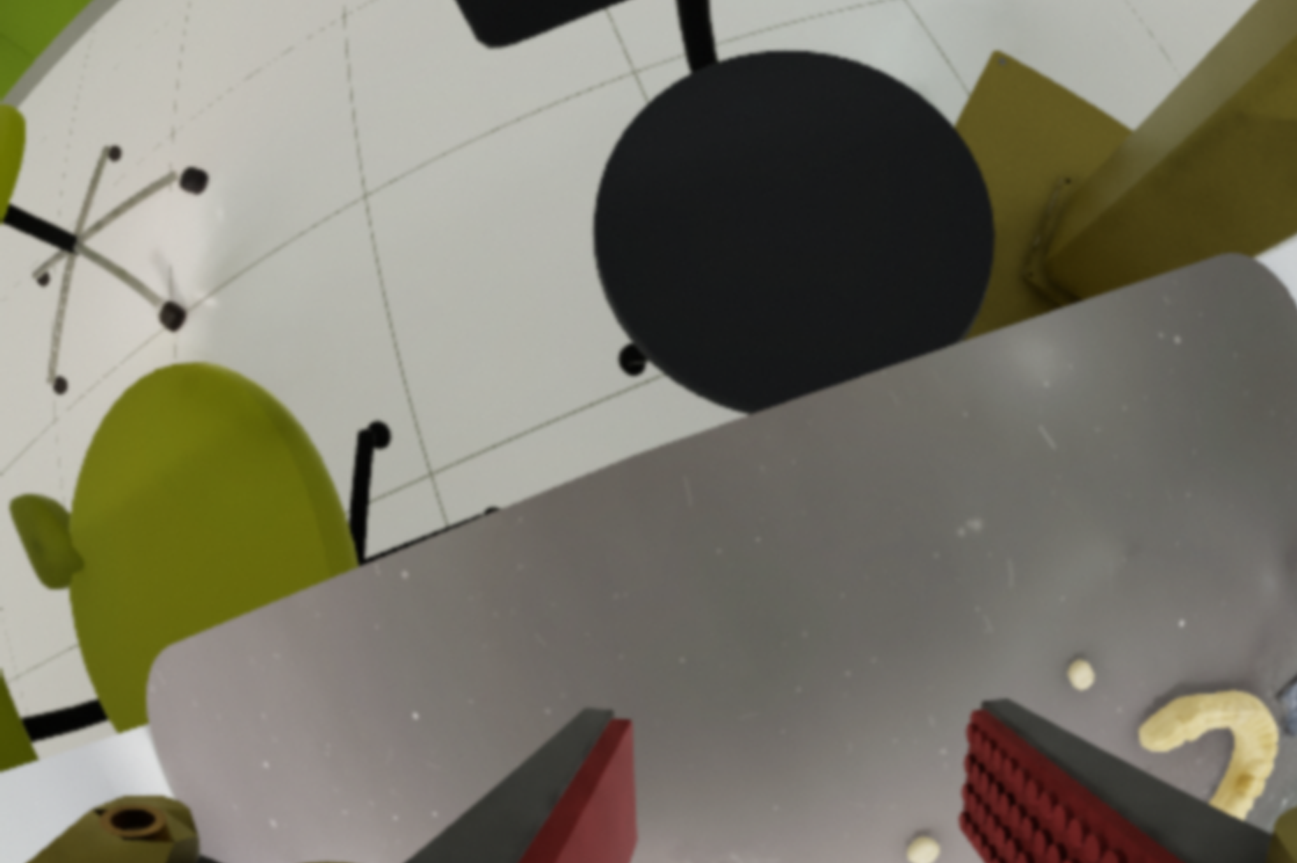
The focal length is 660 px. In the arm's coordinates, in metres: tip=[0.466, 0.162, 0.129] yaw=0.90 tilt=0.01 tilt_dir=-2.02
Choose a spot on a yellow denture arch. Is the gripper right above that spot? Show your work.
Yellow denture arch: at (1179, 727)
Where the gripper would land: (776, 651)
Offset right in the image ≈ 0.132 m
Offset up in the image ≈ -0.033 m
Image right, in the arm's axes = (cos(yaw), sin(yaw)) = (cos(0.90), sin(0.90)) = (0.622, 0.783)
Image up, in the arm's axes = (-sin(yaw), cos(yaw)) = (-0.783, 0.622)
Move = offset right × image right + offset up × image up = 0.132 × (0.622, 0.783) + (-0.033) × (-0.783, 0.622) = (0.108, 0.083) m
Goal = tip + move = (0.466, 0.162) + (0.108, 0.083) = (0.574, 0.245) m
Length of the move = √(0.108² + 0.083²) = 0.136 m
Lined up (within 0.02 m)? 0.136 ≥ 0.02, so no
